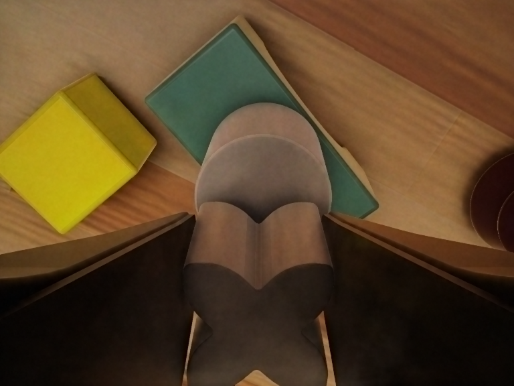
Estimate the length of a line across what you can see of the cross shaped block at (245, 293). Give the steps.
True size ~ 2.3 cm
Endpoints: (185, 293), (331, 293)
Size in the image = 331 - 185 = 146 px
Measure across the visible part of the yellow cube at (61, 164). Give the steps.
True size ~ 3.9 cm
Endpoints: (24, 199), (125, 106)
Size in the image = sqrt((125 - 24)**2 + (199 - 106)**2) = 137 px
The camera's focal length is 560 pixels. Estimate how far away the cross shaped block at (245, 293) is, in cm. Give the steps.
Depth = focal length * true size / size in the image = 560 * 2.3 / 146 = 8.8 cm
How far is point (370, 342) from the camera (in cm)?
6.6
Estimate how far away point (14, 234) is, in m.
0.187
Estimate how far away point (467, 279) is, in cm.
4.0
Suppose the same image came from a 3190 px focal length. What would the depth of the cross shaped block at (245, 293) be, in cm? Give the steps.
Depth = focal length * true size / size in the image = 3190 * 2.3 / 146 = 50.3 cm
